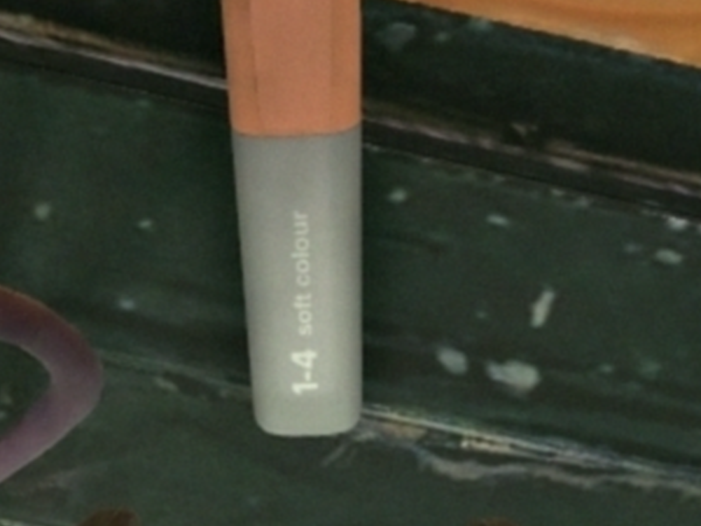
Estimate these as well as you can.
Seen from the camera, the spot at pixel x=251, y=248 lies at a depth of 20.0 cm.
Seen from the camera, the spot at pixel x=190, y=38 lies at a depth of 20.5 cm.
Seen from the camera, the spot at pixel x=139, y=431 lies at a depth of 23.6 cm.
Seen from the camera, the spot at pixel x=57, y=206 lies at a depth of 20.7 cm.
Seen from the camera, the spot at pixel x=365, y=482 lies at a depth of 24.8 cm.
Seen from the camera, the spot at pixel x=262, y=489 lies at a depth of 24.8 cm.
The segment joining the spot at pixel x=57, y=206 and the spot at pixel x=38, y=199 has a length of 0.4 cm.
